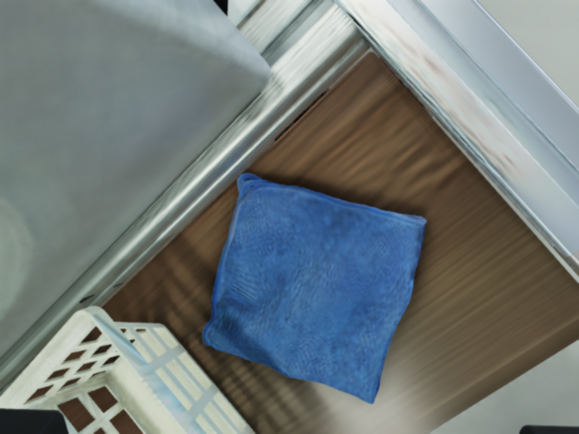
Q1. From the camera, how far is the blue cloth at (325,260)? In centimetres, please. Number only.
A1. 24.9

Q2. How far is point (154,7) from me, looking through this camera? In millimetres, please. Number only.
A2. 125

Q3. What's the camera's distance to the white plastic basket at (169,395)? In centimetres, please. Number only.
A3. 22.8

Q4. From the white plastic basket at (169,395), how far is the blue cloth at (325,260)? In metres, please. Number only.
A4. 0.099

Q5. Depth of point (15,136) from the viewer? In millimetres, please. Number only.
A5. 122

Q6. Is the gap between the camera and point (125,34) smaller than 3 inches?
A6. nope

